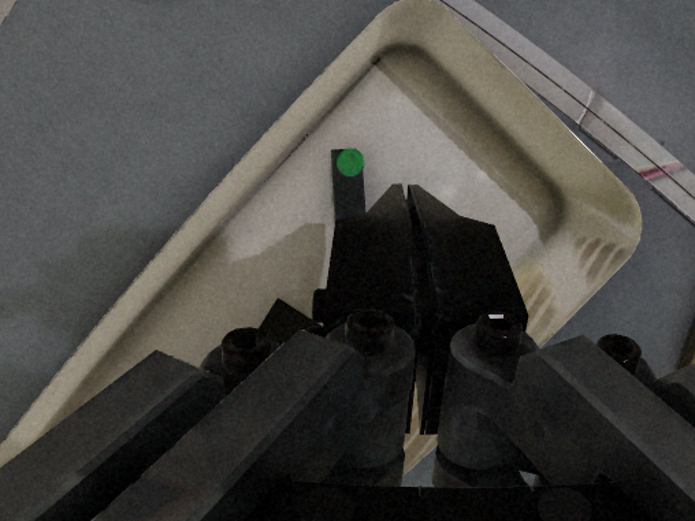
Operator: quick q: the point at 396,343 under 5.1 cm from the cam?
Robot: no
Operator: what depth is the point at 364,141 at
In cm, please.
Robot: 19.2 cm
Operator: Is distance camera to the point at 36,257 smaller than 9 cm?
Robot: no
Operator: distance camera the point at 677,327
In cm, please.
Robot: 19.5 cm
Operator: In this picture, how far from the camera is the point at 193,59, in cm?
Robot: 19.5 cm
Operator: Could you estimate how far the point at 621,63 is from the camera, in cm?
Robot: 18.9 cm
